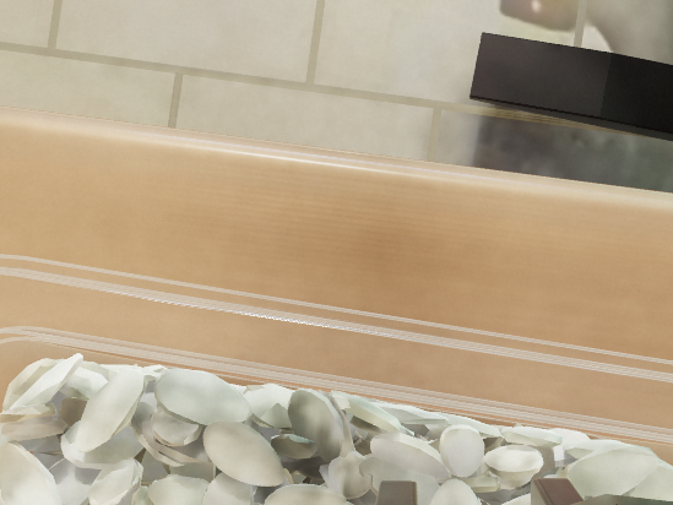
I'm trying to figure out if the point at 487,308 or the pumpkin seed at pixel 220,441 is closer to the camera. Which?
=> The pumpkin seed at pixel 220,441
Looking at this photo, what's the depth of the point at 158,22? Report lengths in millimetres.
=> Roughly 1126 millimetres
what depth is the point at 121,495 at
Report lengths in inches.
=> Roughly 7.1 inches
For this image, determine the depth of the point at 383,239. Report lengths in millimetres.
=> Roughly 227 millimetres
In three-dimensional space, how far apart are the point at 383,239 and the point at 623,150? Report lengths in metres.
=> Roughly 0.921 metres
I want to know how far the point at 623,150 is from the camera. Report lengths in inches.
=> Roughly 42.5 inches
